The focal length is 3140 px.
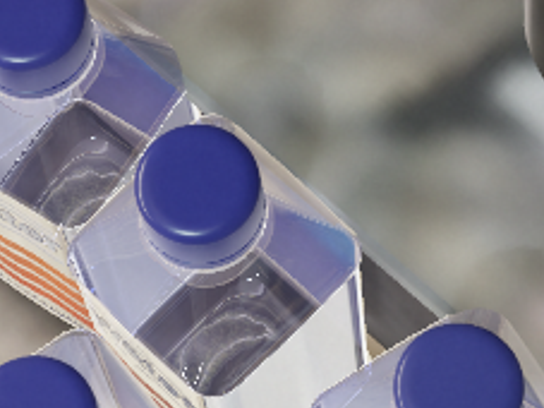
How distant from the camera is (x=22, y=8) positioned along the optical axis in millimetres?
774

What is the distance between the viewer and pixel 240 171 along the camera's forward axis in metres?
0.757

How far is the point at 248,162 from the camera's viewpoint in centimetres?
75.8

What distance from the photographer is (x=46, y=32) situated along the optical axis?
77.1 cm

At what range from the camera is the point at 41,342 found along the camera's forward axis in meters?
0.935

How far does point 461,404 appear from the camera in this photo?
2.414ft

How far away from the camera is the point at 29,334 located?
0.936m

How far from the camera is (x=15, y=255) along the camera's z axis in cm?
88.8

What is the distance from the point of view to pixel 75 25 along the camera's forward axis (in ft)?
2.533
